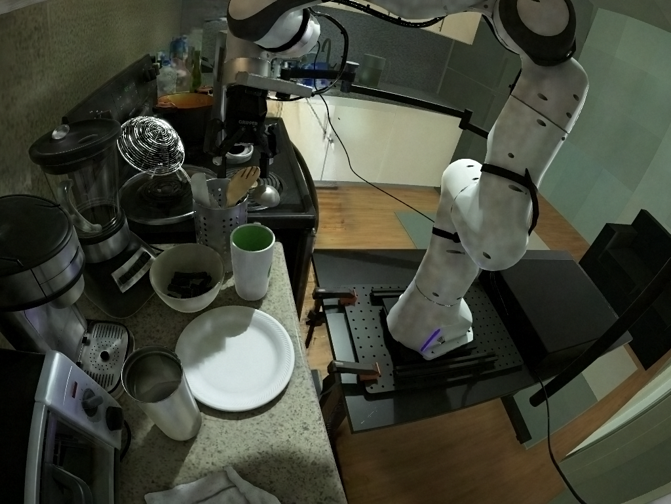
1. How far apart are the white mug at (247,249) and the wooden utensil at (236,193) in real space, point to point? Round it.
About 13 cm.
2. Work out how far the steel tumbler at (172,404) is from the white plate at (261,359). Round it.
About 26 cm.
3. How broad is the white mug at (247,249)? Round it.
About 8 cm.
4. I want to know how far the white bowl at (215,266) is from the blender at (97,199). Round it.
About 28 cm.
5. Out of the white bowl at (215,266) and the blender at (97,199), which is closer in?
The blender.
6. The white mug at (247,249) — depth? Round it.
About 67 cm.
7. What's the camera's distance to the wooden utensil at (236,193)? Round it.
About 59 cm.
